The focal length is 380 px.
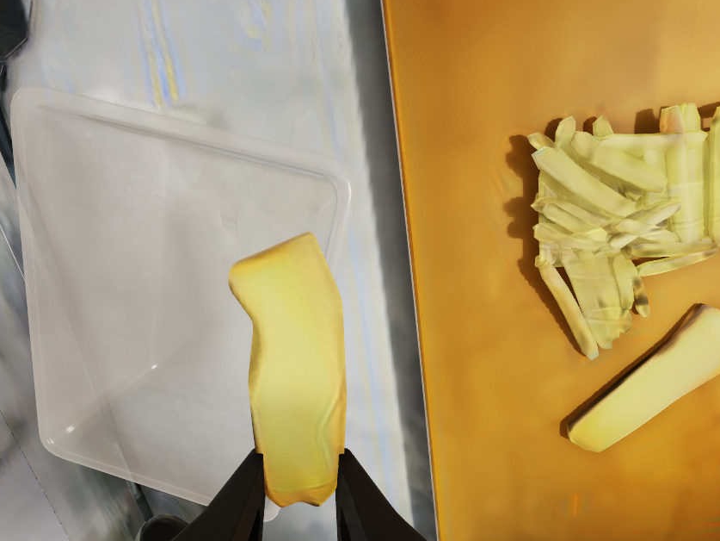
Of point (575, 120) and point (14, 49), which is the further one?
point (14, 49)

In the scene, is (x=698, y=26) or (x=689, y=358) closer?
(x=698, y=26)

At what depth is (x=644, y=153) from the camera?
15.0 cm

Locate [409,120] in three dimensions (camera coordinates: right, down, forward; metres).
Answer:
(0.017, -0.057, 0.161)

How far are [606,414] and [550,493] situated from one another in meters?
0.055

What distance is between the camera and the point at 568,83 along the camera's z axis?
0.507 feet

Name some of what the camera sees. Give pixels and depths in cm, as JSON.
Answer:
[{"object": "pale yellow strip", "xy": [684, 226], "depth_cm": 15.3}, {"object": "yellow food slice", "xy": [305, 340], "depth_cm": 8.0}]

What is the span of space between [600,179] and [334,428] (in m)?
0.135

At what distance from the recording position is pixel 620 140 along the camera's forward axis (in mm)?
148

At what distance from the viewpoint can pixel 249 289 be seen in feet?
0.247

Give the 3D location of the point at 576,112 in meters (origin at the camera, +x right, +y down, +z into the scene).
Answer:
(0.076, -0.055, 0.157)

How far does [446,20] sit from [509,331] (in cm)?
12.5

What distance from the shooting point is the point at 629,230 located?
15.0cm

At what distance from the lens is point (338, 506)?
90 mm

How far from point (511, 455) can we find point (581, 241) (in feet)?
0.368

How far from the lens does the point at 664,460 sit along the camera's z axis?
188 mm

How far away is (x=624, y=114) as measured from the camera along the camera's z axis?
6.14 inches
